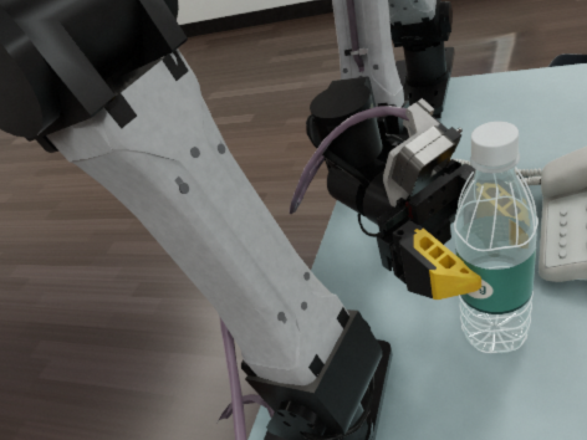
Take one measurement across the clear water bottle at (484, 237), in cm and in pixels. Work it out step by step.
Actual size ~ 5.8 cm
Opposite edges: (455, 237), (536, 237)
Size in the image = 536 - 455 = 81 px
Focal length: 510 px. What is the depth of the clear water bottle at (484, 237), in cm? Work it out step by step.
Depth = focal length * actual size / size in the image = 510 * 5.8 / 81 = 36.5 cm
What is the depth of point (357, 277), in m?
0.600
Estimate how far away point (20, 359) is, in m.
1.755
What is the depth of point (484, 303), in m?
0.423
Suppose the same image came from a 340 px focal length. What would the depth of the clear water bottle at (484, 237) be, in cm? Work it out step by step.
Depth = focal length * actual size / size in the image = 340 * 5.8 / 81 = 24.3 cm
